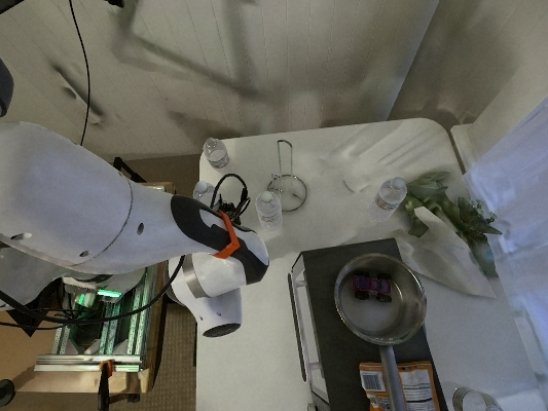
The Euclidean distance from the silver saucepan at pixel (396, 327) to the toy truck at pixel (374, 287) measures 9 cm.
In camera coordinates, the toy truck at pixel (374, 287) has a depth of 57 cm.
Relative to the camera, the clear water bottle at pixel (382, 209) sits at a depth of 80 cm.
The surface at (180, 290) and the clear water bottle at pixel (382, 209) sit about 55 cm from each other.
